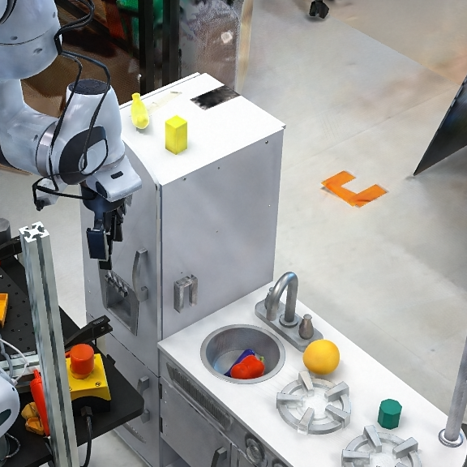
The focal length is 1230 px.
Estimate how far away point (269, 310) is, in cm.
229.0
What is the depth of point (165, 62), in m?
3.525
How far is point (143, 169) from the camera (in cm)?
217.7
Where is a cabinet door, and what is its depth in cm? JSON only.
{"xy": [190, 443], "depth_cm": 247.1}
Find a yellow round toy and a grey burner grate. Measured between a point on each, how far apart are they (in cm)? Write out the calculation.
Yellow round toy: pixel (319, 363), depth ≈ 227.6 cm
Grey burner grate: pixel (300, 413), depth ≈ 223.5 cm
Gap in the image plane ≈ 9.5 cm
Depth gap = 227.6 - 223.5 = 4.1 cm
Distance = sqrt(gap in the image plane^2 + depth gap^2) = sqrt(9.5^2 + 4.1^2) = 10.3 cm
